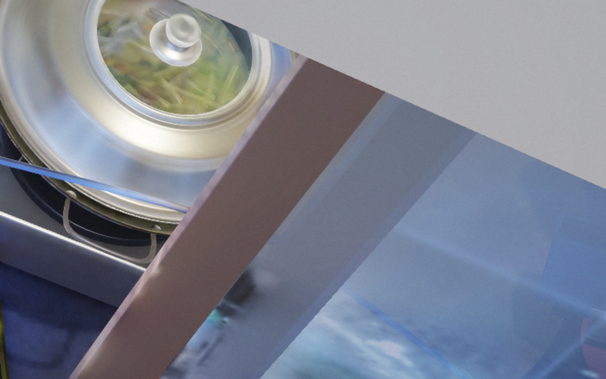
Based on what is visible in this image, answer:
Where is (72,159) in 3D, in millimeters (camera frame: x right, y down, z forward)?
(-215, -28, 2241)

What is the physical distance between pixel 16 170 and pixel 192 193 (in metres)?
0.198

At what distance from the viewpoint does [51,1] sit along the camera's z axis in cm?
227.8

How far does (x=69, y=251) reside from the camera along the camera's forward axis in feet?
7.721

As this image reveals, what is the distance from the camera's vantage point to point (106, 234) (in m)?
2.355

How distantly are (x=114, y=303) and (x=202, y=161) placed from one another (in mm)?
233

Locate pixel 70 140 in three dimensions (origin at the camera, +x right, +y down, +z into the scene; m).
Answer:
(-0.216, -0.045, 2.240)

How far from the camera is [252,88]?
2298 millimetres

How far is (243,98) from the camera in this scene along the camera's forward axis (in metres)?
2.288

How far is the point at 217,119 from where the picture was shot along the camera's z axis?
7.449 ft

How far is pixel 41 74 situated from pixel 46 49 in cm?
2.5

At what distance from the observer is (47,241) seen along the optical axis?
234.6 cm

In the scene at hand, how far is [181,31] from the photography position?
7.440ft

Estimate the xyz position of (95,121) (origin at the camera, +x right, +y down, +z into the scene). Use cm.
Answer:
(-19.3, -6.3, 223.4)

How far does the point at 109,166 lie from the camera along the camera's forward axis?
2240mm

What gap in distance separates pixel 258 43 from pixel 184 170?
156mm

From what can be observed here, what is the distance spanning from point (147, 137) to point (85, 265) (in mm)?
191

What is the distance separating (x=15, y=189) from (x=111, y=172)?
15.0 cm
